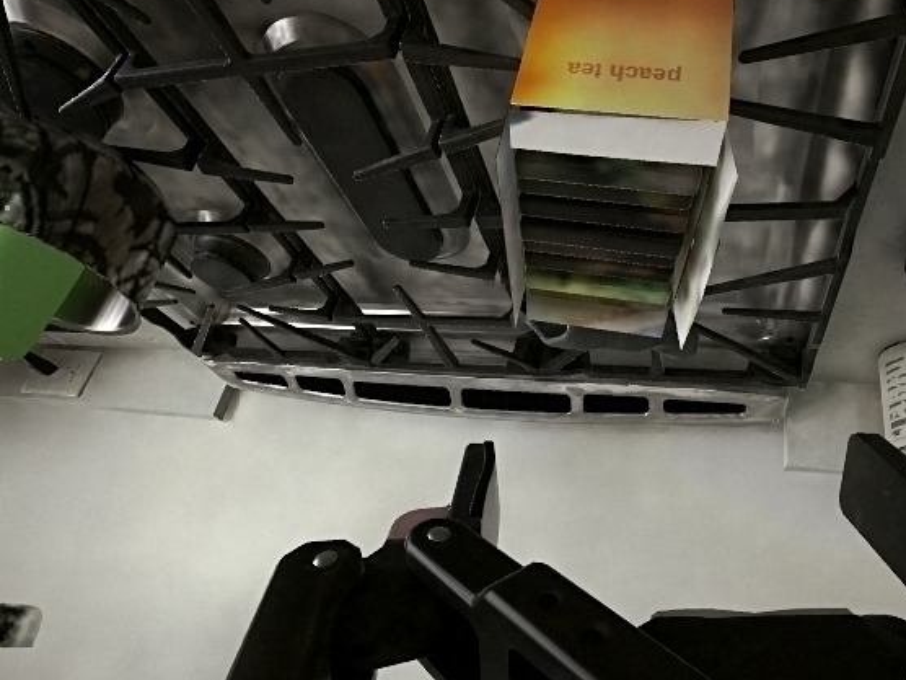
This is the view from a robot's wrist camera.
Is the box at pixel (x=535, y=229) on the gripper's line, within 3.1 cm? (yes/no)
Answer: No
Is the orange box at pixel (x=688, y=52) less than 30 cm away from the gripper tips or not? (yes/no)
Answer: Yes
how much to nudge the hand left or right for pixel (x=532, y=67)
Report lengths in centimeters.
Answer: Left: 3.5 cm
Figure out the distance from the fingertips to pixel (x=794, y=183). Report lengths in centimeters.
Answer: 39.2 cm
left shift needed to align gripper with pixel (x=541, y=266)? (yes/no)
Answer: Yes
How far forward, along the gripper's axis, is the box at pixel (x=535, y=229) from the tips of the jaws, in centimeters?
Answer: 16.0 cm
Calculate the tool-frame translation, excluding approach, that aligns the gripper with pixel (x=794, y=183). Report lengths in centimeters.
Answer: Right: 16.5 cm; up: 5.7 cm
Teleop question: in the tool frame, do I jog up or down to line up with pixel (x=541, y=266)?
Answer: Up
